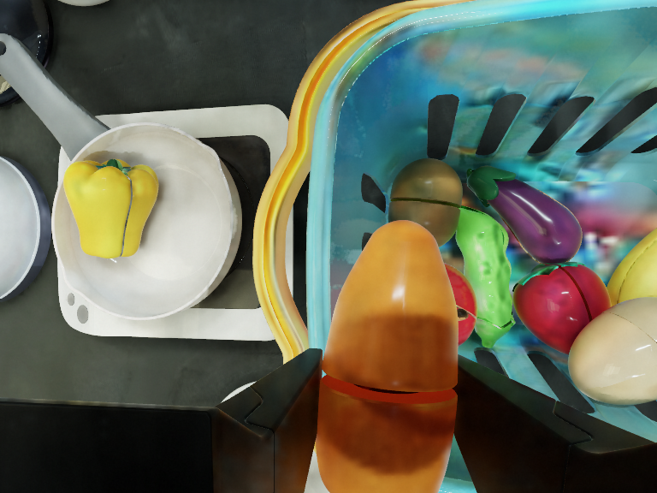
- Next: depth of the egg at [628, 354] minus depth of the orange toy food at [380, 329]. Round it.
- 3 inches.
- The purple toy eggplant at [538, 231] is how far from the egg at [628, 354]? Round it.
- 3 inches.
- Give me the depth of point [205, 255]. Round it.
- 10 inches.
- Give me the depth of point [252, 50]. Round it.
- 11 inches.
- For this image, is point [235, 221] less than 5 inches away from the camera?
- No.
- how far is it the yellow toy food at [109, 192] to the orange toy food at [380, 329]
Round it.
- 7 inches.
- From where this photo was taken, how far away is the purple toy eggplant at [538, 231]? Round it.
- 9 inches.
